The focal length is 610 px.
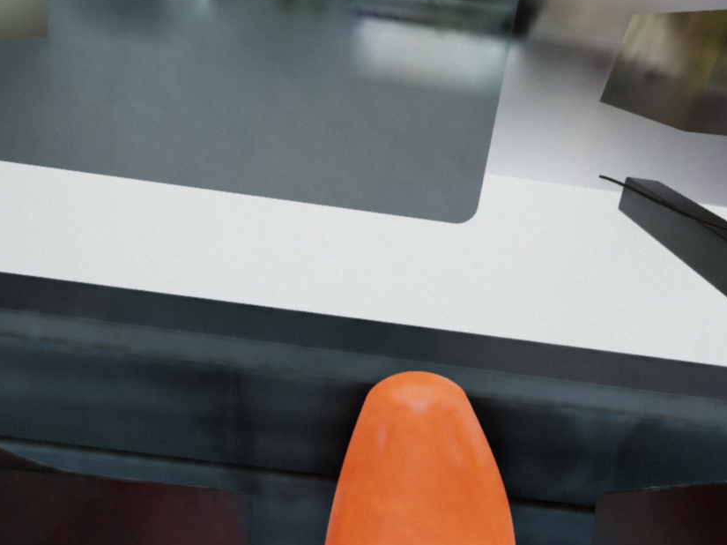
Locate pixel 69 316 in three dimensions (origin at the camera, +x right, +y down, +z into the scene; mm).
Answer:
(-55, 8, 120)

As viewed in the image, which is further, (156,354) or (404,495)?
(156,354)

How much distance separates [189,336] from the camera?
0.118 m

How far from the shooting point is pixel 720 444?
0.370 feet

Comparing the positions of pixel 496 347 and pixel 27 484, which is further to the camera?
pixel 496 347

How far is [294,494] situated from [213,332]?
0.112 feet

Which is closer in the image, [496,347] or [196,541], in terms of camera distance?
[196,541]

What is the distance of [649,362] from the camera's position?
0.431 feet

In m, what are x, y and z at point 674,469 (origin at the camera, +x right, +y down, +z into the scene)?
(0.058, 0.037, 0.115)

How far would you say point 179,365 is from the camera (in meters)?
0.111

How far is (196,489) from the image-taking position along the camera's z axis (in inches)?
3.18

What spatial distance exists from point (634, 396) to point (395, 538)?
57 millimetres

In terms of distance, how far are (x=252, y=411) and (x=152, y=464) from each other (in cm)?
2.2

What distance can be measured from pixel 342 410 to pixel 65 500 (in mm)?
65

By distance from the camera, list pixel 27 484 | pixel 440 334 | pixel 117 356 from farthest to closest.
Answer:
1. pixel 440 334
2. pixel 117 356
3. pixel 27 484

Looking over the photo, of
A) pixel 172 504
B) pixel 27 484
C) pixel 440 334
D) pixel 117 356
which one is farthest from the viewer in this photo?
pixel 440 334

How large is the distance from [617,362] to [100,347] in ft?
0.334

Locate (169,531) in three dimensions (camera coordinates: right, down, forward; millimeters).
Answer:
(-22, 29, 73)

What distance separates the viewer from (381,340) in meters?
0.126

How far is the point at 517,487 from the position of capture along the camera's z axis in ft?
0.387

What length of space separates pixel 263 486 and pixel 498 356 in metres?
0.052

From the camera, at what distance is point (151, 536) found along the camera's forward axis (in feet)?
0.224

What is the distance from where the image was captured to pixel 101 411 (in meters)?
0.115
